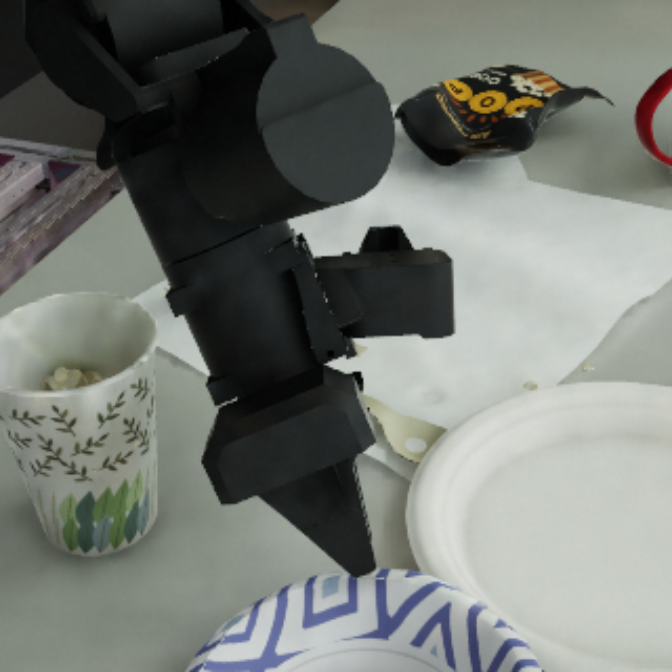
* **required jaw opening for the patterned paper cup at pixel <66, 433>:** 7.6cm
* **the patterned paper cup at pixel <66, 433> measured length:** 13.2cm
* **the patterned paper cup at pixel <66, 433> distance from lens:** 55.8cm
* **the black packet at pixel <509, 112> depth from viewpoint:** 93.8cm
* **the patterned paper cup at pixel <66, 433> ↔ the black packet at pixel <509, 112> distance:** 52.3cm
